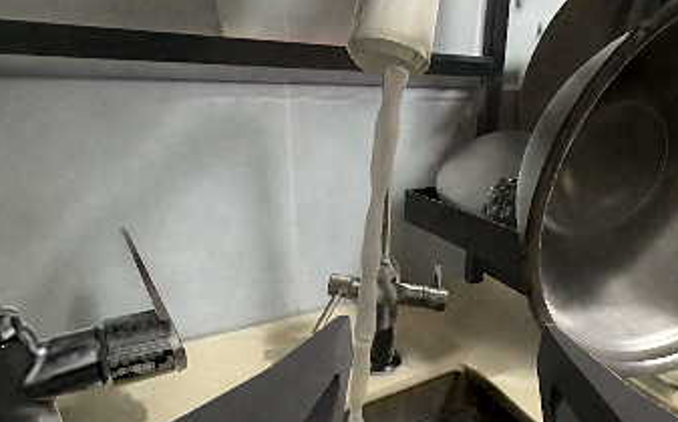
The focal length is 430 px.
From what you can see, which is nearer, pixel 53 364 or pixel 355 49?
pixel 355 49

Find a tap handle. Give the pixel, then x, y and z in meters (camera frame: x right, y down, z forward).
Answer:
(131, 350), at (-0.115, 0.083, 0.272)

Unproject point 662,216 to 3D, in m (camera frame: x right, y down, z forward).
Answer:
(0.165, 0.002, 0.192)

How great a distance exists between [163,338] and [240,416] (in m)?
0.24

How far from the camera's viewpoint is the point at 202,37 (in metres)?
0.35

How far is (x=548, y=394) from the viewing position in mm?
91

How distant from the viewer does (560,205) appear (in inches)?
7.28

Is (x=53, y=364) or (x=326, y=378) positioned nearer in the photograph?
(x=326, y=378)

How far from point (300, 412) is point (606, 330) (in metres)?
0.15

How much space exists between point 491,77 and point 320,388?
435 millimetres

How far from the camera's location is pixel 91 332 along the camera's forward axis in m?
0.28

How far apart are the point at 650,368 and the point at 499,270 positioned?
312 mm

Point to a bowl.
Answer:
(640,141)

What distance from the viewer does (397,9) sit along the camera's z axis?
125 mm

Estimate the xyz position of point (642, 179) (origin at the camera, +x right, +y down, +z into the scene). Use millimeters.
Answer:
(146, -15, 183)

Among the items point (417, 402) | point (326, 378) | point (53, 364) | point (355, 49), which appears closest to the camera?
point (326, 378)

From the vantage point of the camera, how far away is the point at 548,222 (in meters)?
0.19

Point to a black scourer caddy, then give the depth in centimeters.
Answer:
(507, 252), 31.4 centimeters

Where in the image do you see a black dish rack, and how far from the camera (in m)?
(21, 41), 0.314 m

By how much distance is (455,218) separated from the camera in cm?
37.3

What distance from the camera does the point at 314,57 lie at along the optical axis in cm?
37.7
